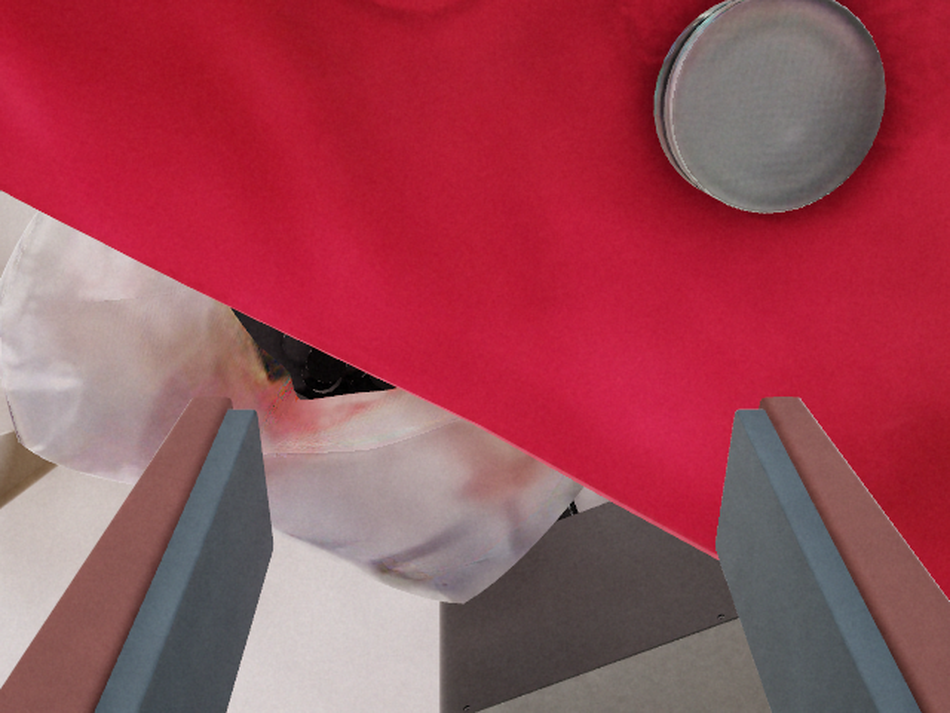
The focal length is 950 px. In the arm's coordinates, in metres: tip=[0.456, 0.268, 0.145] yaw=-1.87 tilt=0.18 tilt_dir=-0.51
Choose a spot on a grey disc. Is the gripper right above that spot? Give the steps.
Grey disc: pixel (754, 67)
Where the gripper would land: (475, 321)
Error right in the picture: about 0.042 m
Error up in the picture: about 0.043 m
Picture right, in the arm's axes = (cos(yaw), sin(yaw)) = (cos(-1.87), sin(-1.87)) = (-0.295, -0.956)
Picture up, in the arm's axes = (-sin(yaw), cos(yaw)) = (0.956, -0.295)
Move = error right * picture right + error up * picture up = 0.042 * (-0.295, -0.956) + 0.043 * (0.956, -0.295) = (0.029, -0.053) m
New position = tip + move = (0.456, 0.268) + (0.029, -0.053) = (0.485, 0.215) m
Length of the move = sqrt(0.029^2 + (-0.053)^2) = 0.060 m
Lined up (within 0.02 m)? 0.060 >= 0.02, so no
